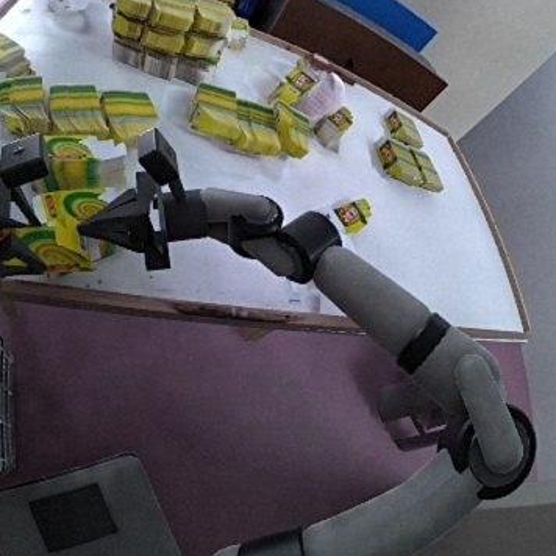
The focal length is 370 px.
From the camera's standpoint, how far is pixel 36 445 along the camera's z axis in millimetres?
847

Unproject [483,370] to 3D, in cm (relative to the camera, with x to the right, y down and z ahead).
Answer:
(17.8, 7.6, 27.3)

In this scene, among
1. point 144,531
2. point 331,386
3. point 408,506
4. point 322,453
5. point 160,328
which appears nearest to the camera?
point 408,506

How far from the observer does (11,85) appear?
21.17 inches

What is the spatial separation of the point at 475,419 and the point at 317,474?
1.210 metres

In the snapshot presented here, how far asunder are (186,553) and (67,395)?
654 mm

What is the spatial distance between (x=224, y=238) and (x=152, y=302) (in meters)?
0.223

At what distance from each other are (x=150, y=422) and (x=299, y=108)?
3.579 ft

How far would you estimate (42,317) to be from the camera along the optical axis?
1.023 m

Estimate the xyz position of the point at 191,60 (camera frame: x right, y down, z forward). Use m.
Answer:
(-0.215, -0.592, 0.846)

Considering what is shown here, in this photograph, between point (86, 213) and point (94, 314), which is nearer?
point (86, 213)

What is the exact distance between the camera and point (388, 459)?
148.2cm

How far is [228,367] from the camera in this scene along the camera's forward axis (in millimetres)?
1299

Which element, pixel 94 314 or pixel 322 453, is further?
pixel 322 453

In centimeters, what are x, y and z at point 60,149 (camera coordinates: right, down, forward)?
(-35.7, -22.1, 50.7)

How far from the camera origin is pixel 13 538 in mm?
562

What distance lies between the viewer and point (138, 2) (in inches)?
24.89

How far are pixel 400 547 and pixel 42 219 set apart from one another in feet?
1.887

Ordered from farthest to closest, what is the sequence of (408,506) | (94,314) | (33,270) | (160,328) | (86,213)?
(160,328), (94,314), (86,213), (33,270), (408,506)

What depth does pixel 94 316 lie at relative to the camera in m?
1.122

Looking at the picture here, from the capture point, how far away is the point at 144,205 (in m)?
0.355

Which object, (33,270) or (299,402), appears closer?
(33,270)

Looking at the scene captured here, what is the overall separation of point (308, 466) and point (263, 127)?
1.187m
